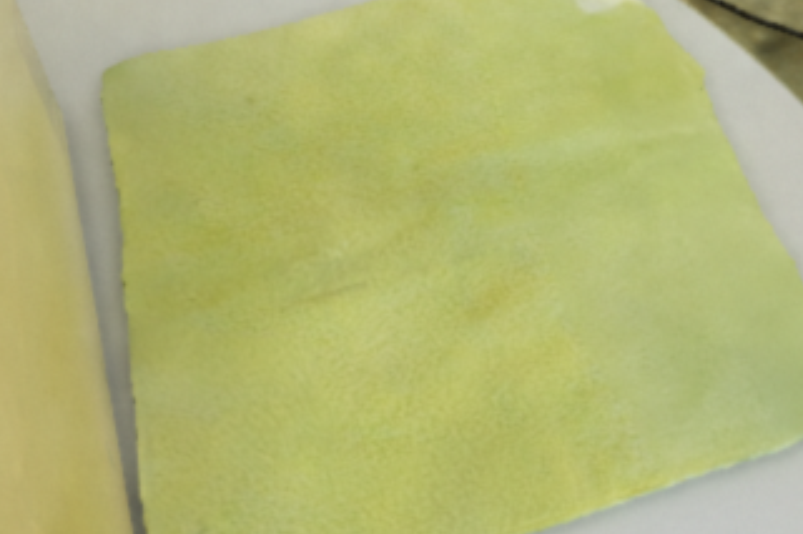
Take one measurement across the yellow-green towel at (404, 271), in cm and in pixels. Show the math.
Real span ≈ 32.0 cm
Edge pixels: (130, 365), (737, 158)
Apparent span = √((737 - 130)² + (365 - 158)²) = 641 px
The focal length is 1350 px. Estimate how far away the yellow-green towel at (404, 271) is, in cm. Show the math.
Distance = focal length · real span / apparent span = 1350 · 32.0 / 641 = 67.4 cm
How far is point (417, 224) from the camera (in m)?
0.686
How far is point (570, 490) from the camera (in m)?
0.588
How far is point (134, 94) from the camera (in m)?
0.746
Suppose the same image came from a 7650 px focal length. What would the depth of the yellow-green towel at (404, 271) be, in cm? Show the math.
Distance = focal length · real span / apparent span = 7650 · 32.0 / 641 = 381.9 cm
